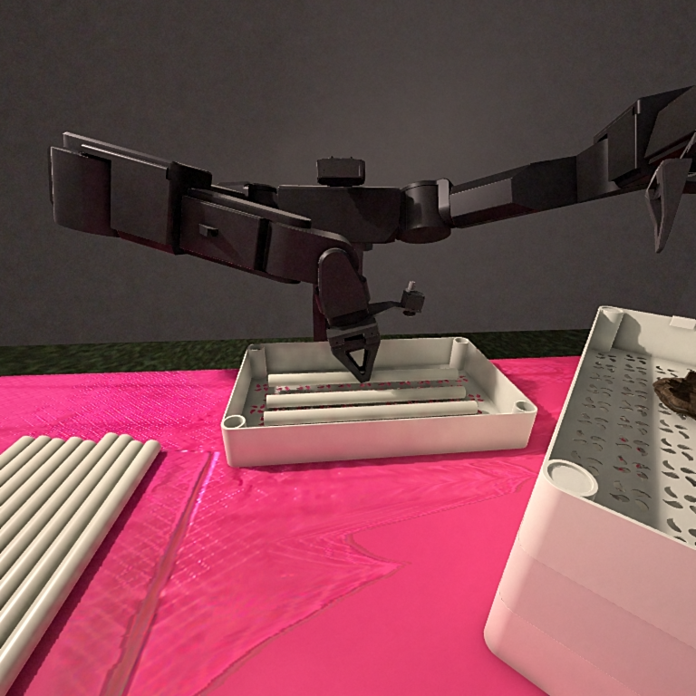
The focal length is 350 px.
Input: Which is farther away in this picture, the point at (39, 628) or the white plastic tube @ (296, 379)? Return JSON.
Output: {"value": "white plastic tube @ (296, 379)"}
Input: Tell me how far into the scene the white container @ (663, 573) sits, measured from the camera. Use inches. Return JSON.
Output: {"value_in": 5.9}
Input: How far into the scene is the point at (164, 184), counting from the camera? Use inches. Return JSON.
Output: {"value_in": 15.4}
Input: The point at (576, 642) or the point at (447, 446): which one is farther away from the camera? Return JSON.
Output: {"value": "point at (447, 446)"}
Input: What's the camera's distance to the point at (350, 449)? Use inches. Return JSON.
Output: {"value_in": 15.4}
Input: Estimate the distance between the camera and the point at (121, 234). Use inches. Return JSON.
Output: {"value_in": 17.0}
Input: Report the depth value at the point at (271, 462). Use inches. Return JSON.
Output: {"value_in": 15.2}
